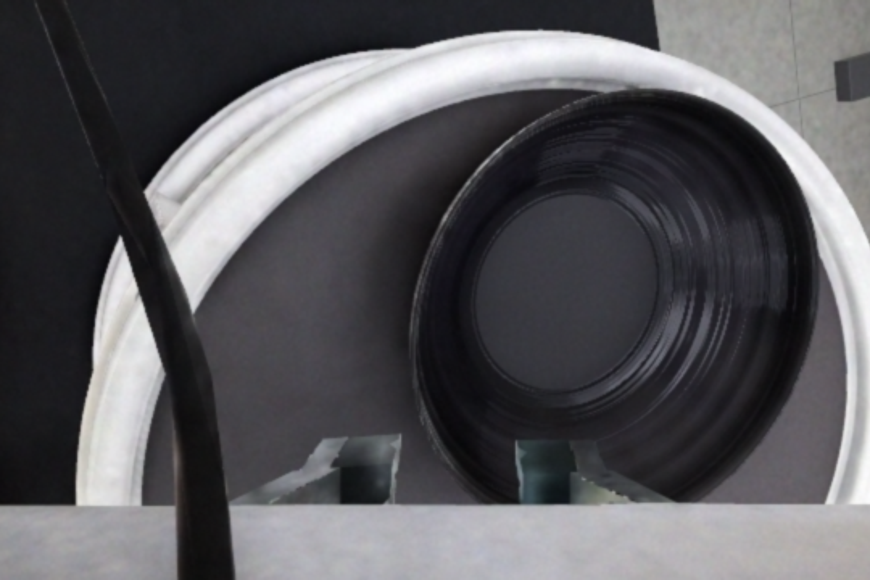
Does the hand's line of travel pass the black round container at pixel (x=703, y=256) at a distance of 3.8 centimeters or less?
[A] Yes
[B] No
B
Say whether the arm needs to shift left or right to align with the spot at pixel (x=690, y=447).
[A] left
[B] right
B
side-to-side offset of the spot at pixel (x=716, y=287) from fingertips
[A] 9.1 centimeters to the right
[B] 9.1 centimeters to the left
A
